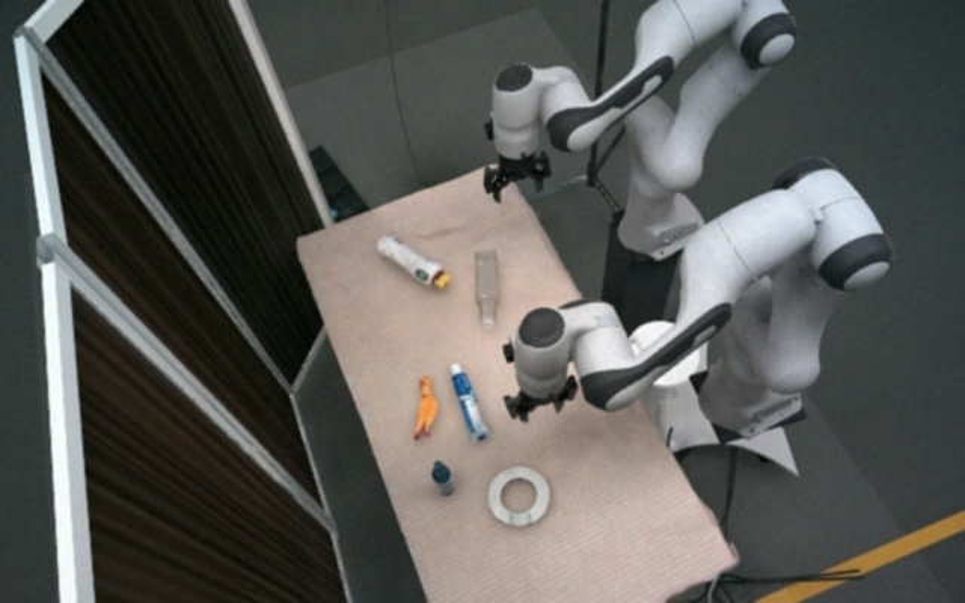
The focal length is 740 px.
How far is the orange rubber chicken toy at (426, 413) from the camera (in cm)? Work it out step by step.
Physical span ~ 13.2 cm
Edge pixels: (424, 435), (429, 381)
Span in pixels = sqrt((429 - 424)**2 + (435 - 381)**2) = 54 px
Distance from the camera = focal length * physical span / span in pixels = 740 * 13.2 / 54 = 180.9 cm
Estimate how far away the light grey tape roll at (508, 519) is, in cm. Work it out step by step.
Physical span ~ 12.9 cm
Edge pixels: (488, 497), (548, 497)
Span in pixels = 548 - 488 = 60 px
Distance from the camera = focal length * physical span / span in pixels = 740 * 12.9 / 60 = 159.1 cm
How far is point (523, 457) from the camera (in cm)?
164.6
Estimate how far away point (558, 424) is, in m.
1.68
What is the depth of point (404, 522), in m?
1.59
